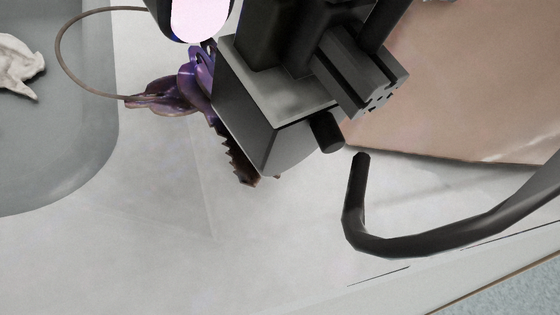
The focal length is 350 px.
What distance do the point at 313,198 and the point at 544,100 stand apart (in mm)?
94

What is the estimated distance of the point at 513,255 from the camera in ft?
1.065

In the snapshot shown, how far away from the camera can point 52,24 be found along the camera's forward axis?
0.863 ft

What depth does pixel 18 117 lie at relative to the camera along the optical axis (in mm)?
223

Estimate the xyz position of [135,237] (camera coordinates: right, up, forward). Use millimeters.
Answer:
(-52, -29, 125)

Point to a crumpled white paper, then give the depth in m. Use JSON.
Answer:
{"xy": [16, 60], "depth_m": 0.234}

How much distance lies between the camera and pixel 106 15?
0.636 ft

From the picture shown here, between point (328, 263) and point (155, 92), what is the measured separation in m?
0.084

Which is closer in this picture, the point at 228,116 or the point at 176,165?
the point at 228,116

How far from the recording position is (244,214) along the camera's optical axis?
5.38 inches

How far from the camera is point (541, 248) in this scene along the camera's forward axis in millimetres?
348

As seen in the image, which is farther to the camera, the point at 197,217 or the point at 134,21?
the point at 134,21

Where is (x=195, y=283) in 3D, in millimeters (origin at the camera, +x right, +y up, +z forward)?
(-29, -43, 118)

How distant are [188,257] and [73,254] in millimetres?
38

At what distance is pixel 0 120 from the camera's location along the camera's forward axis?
0.220 m

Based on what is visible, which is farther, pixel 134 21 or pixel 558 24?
pixel 134 21

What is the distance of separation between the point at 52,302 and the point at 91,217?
0.097 feet

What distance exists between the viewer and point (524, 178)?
0.163m
